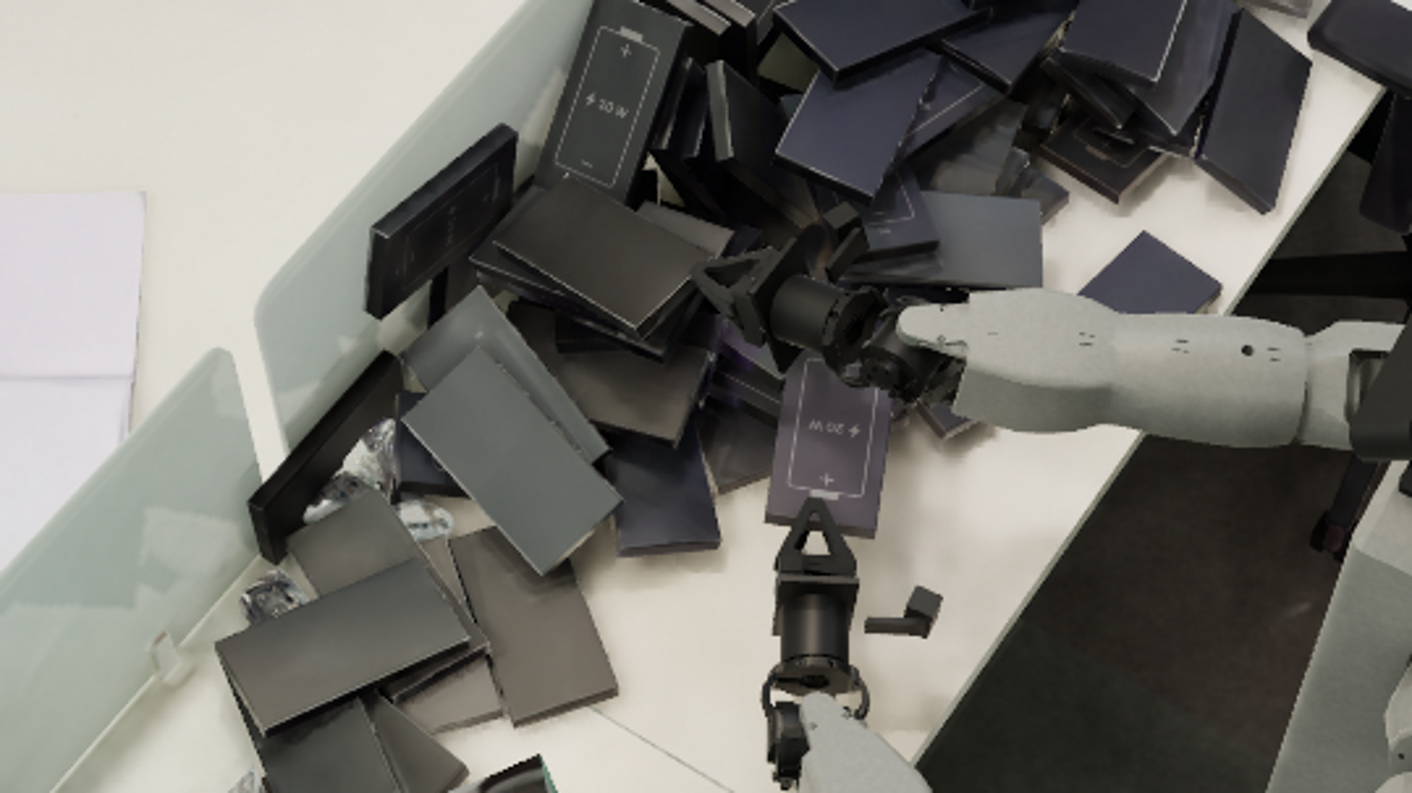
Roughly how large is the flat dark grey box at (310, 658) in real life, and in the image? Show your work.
True size ≈ 18.9 cm
Opposite edges: (238, 691), (444, 599)
Apparent size = √((444 - 238)² + (691 - 599)²) = 226 px
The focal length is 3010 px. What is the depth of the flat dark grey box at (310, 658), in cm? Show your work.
Depth = focal length · true size / apparent size = 3010 · 18.9 / 226 = 251.7 cm
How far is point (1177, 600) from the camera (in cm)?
344.6
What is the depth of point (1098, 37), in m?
2.800
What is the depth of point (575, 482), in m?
2.574
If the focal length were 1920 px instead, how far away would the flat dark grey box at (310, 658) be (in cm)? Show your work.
Depth = focal length · true size / apparent size = 1920 · 18.9 / 226 = 160.6 cm
